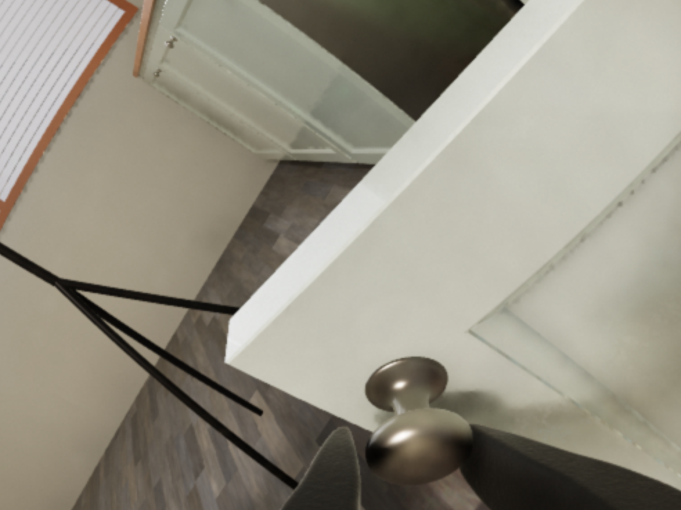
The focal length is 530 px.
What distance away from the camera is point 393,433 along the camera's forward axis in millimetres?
129

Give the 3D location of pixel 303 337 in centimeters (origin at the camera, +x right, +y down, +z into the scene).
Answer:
(-1.0, 2.3, 14.2)

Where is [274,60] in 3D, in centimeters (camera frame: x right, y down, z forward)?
(-15.2, -46.6, 118.8)

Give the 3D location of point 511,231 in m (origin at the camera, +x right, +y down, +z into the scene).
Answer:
(0.043, -0.006, 0.127)

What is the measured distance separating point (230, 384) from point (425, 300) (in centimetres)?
177.7

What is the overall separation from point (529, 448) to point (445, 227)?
0.192 ft

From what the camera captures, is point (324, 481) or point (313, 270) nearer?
point (324, 481)

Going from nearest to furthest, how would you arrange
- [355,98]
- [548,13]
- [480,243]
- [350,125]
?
[548,13] < [480,243] < [355,98] < [350,125]

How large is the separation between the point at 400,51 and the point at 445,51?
0.10m

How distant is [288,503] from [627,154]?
112 millimetres

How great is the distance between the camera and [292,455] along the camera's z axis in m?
1.28

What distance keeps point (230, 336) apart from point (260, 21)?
99.4 cm

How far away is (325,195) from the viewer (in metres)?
2.01

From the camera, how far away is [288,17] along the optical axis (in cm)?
87.5

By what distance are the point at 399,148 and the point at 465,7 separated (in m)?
0.55

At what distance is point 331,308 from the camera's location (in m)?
0.14

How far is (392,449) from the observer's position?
0.424 feet

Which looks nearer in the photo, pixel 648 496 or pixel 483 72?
pixel 648 496

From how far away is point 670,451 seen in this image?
22.3 centimetres

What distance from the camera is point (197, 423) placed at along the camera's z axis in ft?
6.09

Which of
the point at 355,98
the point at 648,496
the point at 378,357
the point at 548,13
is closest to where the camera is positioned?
the point at 648,496

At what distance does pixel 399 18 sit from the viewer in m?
0.69
